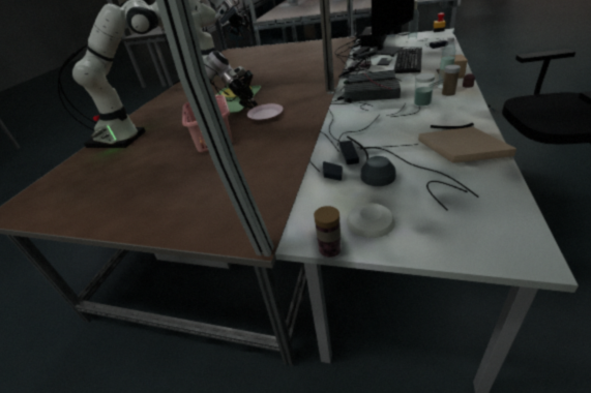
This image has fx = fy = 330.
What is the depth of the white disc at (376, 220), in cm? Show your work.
Physical size ≈ 13.4 cm
Opposite edges: (346, 220), (395, 220)
Size in pixels = 395 − 346 = 49 px
Distance = focal length × physical size ÷ size in pixels = 330 × 13.4 ÷ 49 = 90.2 cm
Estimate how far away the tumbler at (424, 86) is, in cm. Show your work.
Physical size ≈ 14.1 cm
Opposite edges: (423, 106), (425, 73)
Size in pixels = √((425 − 423)² + (106 − 73)²) = 33 px
Distance = focal length × physical size ÷ size in pixels = 330 × 14.1 ÷ 33 = 141.0 cm
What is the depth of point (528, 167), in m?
2.14
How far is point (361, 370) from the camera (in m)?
1.30
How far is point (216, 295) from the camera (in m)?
1.71
